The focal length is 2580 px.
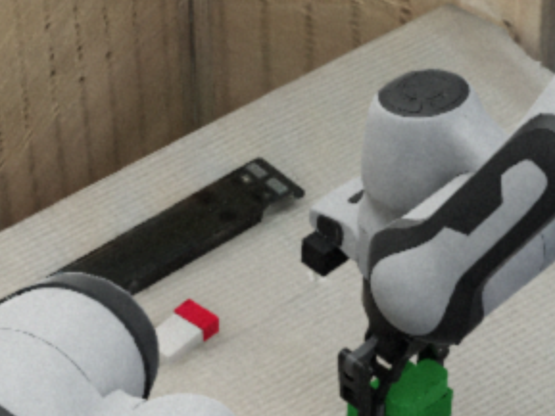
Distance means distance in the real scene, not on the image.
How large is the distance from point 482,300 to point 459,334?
31mm

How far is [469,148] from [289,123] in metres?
0.71

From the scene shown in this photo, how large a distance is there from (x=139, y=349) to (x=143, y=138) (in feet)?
4.93

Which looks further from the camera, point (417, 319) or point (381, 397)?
point (381, 397)

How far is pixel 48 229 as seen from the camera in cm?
248.9

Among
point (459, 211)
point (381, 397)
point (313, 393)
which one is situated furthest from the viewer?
point (313, 393)

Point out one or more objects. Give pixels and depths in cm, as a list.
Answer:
- long black flat bar (146, 265): 242.4 cm

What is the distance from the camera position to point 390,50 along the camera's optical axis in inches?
106.42

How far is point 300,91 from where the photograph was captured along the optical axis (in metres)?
2.65

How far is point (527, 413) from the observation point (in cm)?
230.3

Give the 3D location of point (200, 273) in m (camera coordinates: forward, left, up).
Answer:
(2.442, 0.073, -0.062)

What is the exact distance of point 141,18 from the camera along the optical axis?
2.93 m

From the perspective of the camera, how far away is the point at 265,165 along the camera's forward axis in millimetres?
2527

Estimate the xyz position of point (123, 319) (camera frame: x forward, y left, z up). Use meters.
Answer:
(1.529, 0.091, -0.066)

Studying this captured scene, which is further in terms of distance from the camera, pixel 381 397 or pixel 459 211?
pixel 381 397

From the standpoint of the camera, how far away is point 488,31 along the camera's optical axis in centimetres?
273.2

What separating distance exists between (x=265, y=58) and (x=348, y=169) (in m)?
0.48

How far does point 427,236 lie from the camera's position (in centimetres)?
183.6
